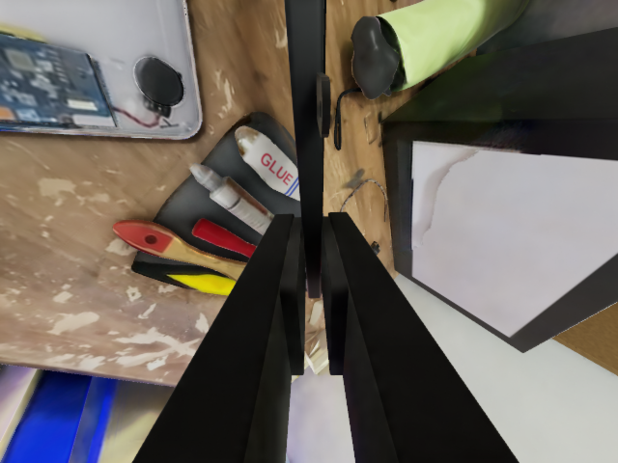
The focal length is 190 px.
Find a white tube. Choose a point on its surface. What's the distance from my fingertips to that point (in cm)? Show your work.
Where the fingertips would meet: at (312, 249), depth ≈ 7.1 cm
White tube: at (255, 211), depth ≈ 16.4 cm
Forward = object depth - fingertip depth = 16.4 - 7.1 = 9.3 cm
Right of the fingertips ≈ -4.8 cm
Down from the fingertips ≈ -2.4 cm
Distance = √(forward² + right² + down²) = √(9.3² + (-4.8)² + (-2.4)²) = 10.7 cm
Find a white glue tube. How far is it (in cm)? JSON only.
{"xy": [249, 142], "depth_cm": 14.9}
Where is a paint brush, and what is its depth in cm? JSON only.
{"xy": [149, 243], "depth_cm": 14.3}
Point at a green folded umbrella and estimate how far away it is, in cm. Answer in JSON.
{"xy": [415, 48], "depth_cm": 15.8}
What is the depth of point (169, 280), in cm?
17.5
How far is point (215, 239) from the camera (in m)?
0.161
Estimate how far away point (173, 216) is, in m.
0.154
